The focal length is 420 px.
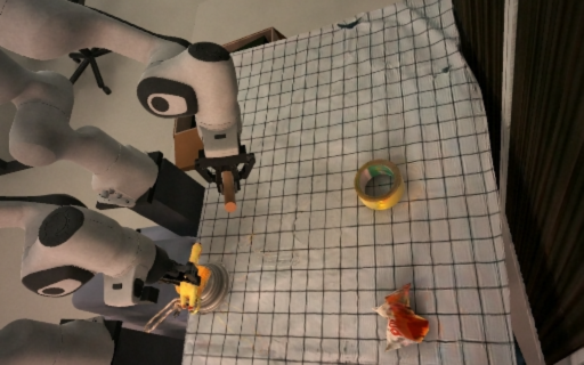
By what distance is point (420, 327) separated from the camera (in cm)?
76.1

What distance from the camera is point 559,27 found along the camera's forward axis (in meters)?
0.477

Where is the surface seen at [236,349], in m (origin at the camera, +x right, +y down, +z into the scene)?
(-0.122, 0.367, 0.914)

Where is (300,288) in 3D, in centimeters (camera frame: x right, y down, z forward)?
(1.9, 23.4, 92.1)

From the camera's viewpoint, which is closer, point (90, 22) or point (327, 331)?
point (90, 22)

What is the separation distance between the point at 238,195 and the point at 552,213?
2.314 ft

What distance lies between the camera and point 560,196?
0.625 metres

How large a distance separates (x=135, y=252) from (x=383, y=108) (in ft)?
2.186

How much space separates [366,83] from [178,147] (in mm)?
843

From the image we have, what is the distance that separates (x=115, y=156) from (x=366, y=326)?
0.777m

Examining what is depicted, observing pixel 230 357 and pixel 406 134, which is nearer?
pixel 230 357

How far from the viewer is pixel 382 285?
85.0 cm

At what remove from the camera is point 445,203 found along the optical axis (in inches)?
34.31

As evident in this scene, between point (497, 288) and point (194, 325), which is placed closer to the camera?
point (497, 288)

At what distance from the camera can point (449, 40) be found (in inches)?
40.76

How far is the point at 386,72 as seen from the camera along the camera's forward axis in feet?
3.549

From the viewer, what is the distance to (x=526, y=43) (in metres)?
0.644
